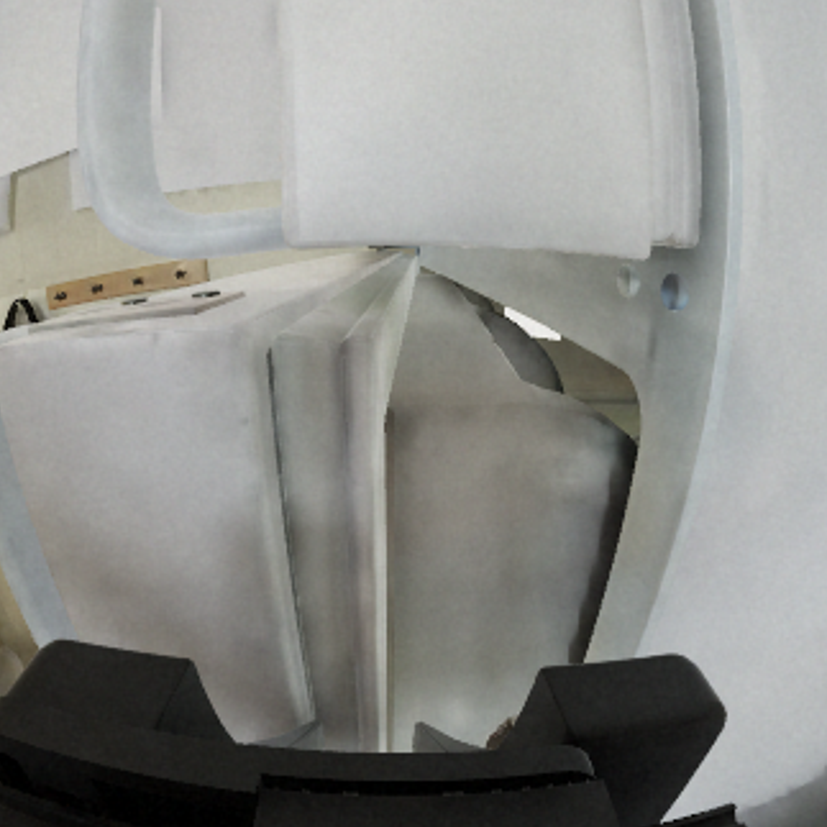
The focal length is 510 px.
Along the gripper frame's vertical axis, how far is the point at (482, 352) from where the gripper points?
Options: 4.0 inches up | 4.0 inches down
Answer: 4.0 inches up
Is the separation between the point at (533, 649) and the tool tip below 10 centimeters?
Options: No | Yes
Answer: Yes
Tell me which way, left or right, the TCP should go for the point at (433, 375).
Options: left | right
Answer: right
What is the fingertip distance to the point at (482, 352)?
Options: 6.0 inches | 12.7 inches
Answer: 6.0 inches
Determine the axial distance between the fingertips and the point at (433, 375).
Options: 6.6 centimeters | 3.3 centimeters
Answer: 6.6 centimeters
